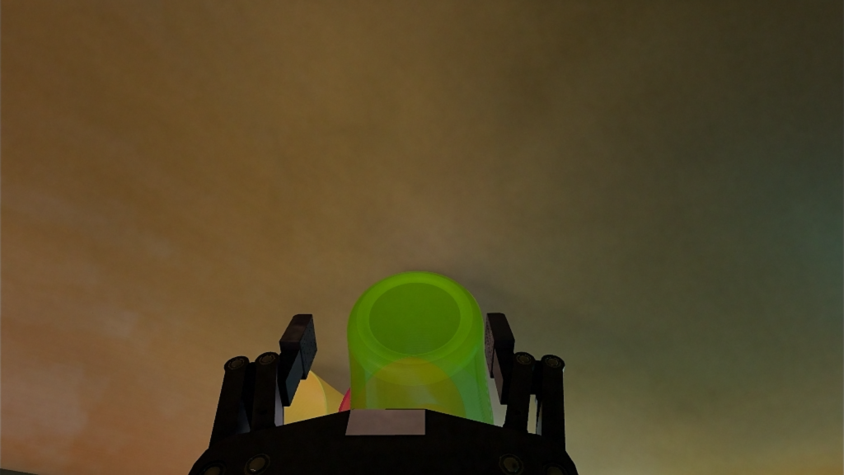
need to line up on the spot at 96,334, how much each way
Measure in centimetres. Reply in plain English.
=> Needs 17.8cm left and 4.1cm down to point at the spot at 96,334.
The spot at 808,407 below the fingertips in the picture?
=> Yes.
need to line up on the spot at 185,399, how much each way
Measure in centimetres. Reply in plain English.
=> Needs 17.0cm left and 12.9cm down to point at the spot at 185,399.
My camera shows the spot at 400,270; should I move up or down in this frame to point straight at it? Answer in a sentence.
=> The gripper should go up.
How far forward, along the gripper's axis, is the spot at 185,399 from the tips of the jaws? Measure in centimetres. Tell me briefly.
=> Roughly 8.9cm ahead of the tips.
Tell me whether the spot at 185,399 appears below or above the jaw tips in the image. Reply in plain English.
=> The spot at 185,399 appears below the jaw tips in the image.
